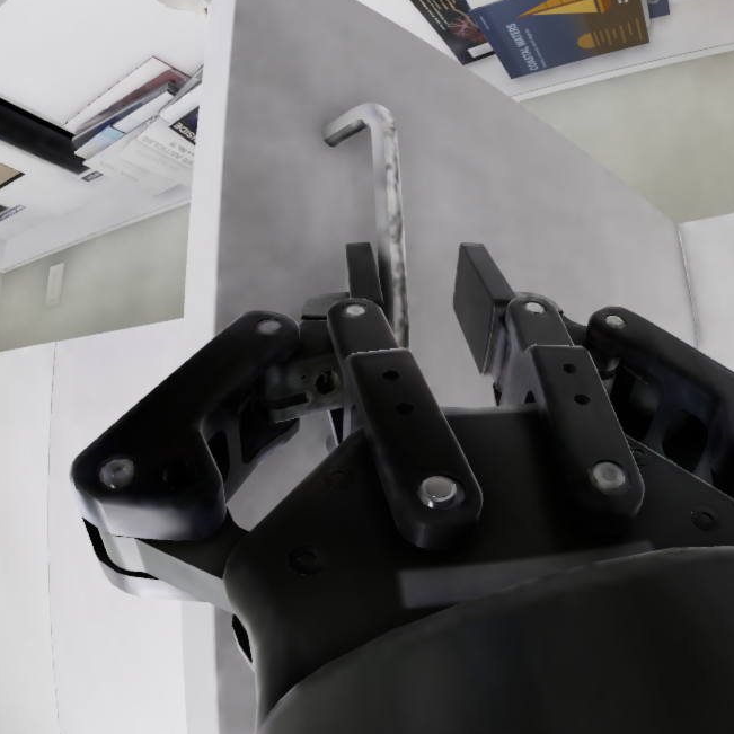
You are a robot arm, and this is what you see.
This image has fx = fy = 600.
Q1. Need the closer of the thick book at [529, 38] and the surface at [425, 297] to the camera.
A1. The surface at [425, 297], by the look of it.

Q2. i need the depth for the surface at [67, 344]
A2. I'd estimate 86.9 cm.

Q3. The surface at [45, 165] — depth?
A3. I'd estimate 120.0 cm.

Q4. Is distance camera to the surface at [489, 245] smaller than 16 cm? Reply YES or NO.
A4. NO

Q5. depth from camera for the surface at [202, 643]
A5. The camera is 14.3 cm from the surface at [202, 643].

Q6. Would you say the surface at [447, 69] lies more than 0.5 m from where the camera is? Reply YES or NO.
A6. NO

